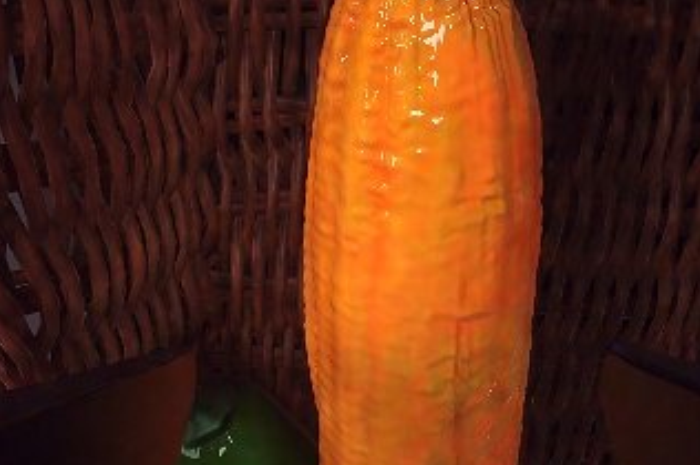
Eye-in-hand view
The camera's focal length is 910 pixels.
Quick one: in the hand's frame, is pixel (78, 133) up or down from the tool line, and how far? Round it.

up 0.03 metres

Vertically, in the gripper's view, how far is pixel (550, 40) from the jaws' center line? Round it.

up 0.04 metres

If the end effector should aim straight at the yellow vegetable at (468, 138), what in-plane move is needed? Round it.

right 0.01 metres, up 0.03 metres

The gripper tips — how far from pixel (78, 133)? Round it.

0.07 metres

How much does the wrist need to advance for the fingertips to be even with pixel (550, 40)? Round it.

0.06 metres

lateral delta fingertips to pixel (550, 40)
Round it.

right 0.03 metres

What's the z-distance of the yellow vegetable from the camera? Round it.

0.15 metres

